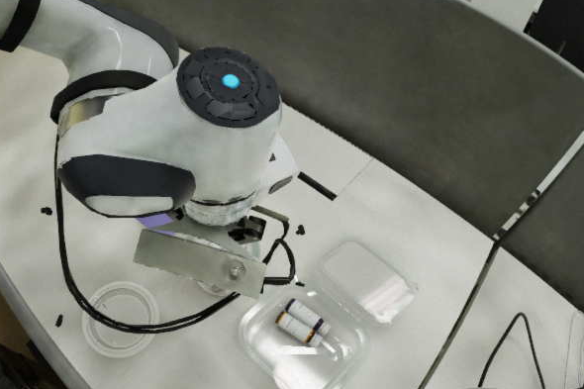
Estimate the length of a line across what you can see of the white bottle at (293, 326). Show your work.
Physical span ≈ 6.3 cm
Edge pixels: (278, 316), (311, 338)
Span in the image = √((311 - 278)² + (338 - 316)²) = 40 px
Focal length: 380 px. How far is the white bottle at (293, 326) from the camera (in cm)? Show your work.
Depth = focal length · physical span / span in the image = 380 · 6.3 / 40 = 59.9 cm
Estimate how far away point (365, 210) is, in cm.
75.6
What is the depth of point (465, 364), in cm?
59.4
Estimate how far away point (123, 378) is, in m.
0.537
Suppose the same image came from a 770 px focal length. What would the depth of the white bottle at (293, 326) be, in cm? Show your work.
Depth = focal length · physical span / span in the image = 770 · 6.3 / 40 = 121.3 cm
